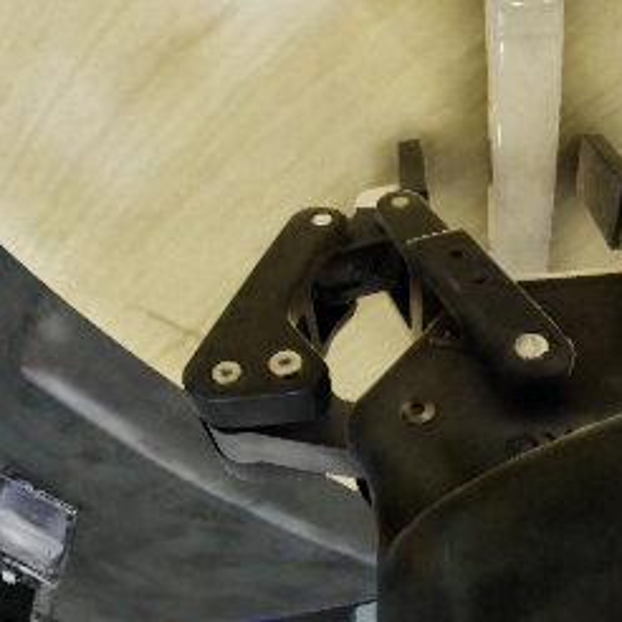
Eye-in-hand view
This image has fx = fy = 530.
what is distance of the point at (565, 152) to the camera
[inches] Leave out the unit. 6.0
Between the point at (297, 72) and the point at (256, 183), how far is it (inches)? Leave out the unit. 1.6
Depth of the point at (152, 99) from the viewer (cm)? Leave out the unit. 15.9
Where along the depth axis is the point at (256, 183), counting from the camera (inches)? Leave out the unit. 6.9
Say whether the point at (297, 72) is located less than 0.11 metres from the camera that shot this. no
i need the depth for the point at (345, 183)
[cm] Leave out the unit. 17.1
